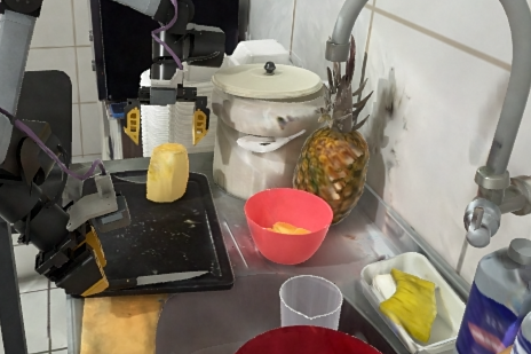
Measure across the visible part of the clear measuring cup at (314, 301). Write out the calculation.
True size ~ 8.7 cm
Edges: (280, 299), (342, 303)
Apparent size = sqrt((342 - 280)**2 + (303 - 299)**2) = 62 px
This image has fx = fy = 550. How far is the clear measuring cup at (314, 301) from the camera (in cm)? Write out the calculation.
Depth = focal length * true size / apparent size = 550 * 8.7 / 62 = 77.2 cm
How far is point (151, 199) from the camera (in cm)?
99.3
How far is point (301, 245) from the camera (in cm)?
82.0
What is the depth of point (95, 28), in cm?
144.9
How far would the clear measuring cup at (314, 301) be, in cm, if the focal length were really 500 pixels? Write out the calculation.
Depth = focal length * true size / apparent size = 500 * 8.7 / 62 = 70.2 cm
